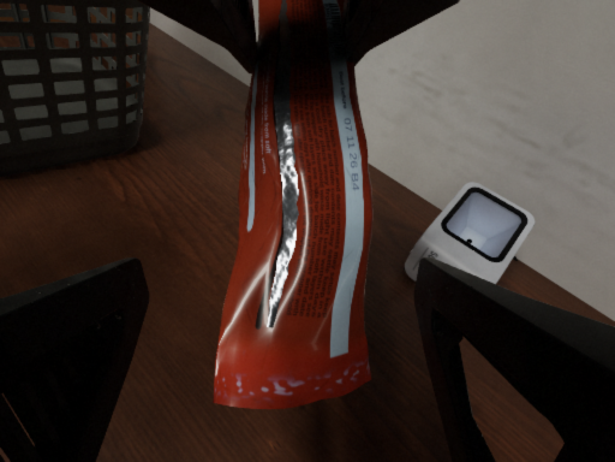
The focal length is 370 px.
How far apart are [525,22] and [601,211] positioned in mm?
236

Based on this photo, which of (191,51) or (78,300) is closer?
(78,300)

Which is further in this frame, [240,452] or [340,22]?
[240,452]

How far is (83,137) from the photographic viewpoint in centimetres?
41.8

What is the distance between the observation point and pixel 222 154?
53.2 centimetres

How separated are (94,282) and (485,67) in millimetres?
513

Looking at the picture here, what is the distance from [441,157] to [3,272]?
20.62 inches

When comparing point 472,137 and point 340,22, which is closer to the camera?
point 340,22

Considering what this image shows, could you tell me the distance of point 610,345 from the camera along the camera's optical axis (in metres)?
0.045

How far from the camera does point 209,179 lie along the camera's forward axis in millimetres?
483

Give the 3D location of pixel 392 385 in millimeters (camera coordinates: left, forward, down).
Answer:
(-76, 332, 138)

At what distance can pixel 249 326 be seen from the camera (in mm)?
111

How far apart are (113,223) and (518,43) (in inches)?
19.52

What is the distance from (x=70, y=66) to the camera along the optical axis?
55.4cm

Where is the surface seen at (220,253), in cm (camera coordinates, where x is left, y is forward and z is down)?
(9.3, 39.6, 2.4)

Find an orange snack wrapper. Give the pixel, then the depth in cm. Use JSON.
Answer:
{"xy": [268, 344], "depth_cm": 10.9}

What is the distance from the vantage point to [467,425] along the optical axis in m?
0.074

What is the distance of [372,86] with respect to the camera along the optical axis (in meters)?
0.562
